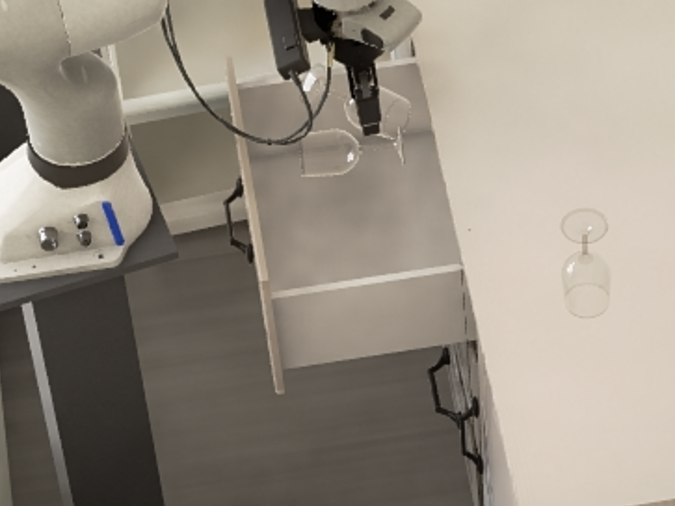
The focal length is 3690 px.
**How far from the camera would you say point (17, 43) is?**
4.06 m

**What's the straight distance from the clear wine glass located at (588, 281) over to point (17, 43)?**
0.69 m

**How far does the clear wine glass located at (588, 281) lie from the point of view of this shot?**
4.16 m

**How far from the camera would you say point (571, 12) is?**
4.54 m

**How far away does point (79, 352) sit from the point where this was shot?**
4.44 m

